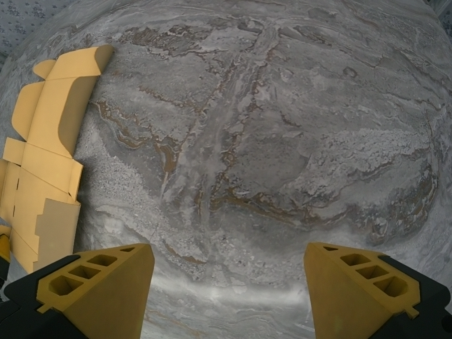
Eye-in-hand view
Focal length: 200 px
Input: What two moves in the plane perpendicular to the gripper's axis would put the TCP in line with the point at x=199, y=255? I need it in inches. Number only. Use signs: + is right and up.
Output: [-0.9, -1.9]
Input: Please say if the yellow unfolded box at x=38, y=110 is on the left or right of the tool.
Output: left
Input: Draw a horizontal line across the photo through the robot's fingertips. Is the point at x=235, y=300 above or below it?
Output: below
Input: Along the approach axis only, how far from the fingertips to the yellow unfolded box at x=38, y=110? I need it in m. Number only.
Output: 0.145
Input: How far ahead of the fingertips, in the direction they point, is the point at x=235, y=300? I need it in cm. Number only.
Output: 2.3
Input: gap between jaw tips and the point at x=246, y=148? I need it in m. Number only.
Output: 0.086
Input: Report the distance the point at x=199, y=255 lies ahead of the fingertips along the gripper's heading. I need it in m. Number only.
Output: 0.045
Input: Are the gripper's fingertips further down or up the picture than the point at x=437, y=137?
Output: down
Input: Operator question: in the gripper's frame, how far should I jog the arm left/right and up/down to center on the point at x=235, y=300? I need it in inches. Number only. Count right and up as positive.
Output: [0.2, -3.2]
